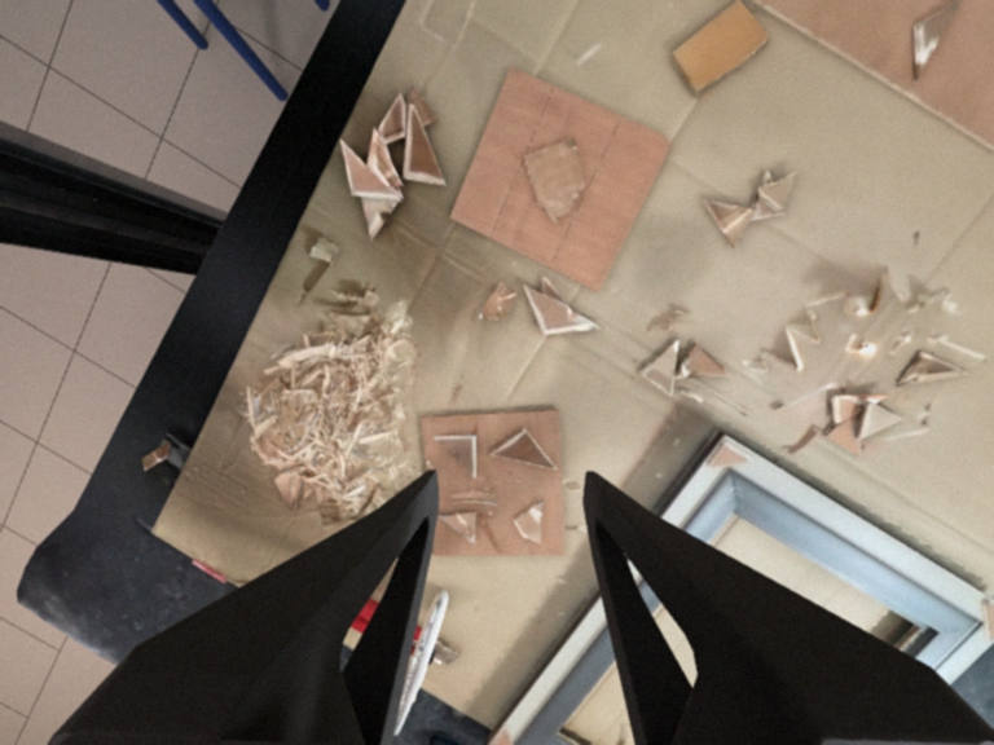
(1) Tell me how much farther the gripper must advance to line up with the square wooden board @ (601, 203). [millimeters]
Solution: 201 mm
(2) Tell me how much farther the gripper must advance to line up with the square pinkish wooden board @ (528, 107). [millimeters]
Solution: 219 mm
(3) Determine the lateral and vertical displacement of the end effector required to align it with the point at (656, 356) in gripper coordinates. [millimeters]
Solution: Right by 127 mm, down by 11 mm
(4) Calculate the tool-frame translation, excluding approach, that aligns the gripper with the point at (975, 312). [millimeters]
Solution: Right by 375 mm, up by 27 mm
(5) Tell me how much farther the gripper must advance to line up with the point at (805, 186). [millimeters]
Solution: 205 mm
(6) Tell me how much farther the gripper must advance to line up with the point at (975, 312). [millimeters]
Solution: 179 mm
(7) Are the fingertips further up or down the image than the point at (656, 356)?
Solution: Down
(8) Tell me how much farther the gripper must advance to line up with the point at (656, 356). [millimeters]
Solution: 175 mm
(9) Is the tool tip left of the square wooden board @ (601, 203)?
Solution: Yep
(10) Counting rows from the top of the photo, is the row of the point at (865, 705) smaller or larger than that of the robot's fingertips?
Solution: Larger
